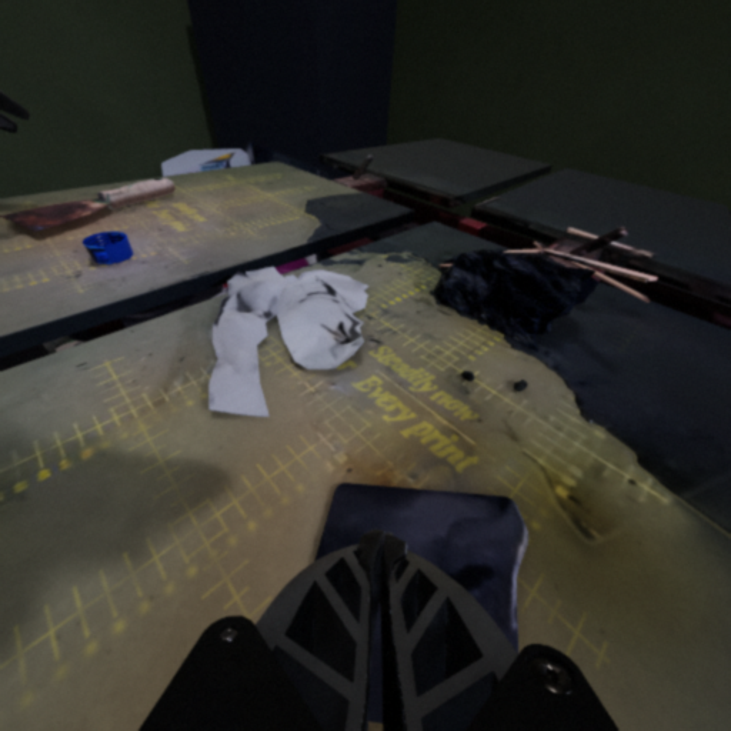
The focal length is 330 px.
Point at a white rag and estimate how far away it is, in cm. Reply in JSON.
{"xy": [307, 307], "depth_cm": 29.1}
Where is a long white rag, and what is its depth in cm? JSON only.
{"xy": [233, 364], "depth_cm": 24.6}
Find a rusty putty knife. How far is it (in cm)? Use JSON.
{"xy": [27, 220], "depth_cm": 40.6}
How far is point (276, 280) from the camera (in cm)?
32.9
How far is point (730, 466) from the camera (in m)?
0.21
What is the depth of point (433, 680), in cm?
6.2
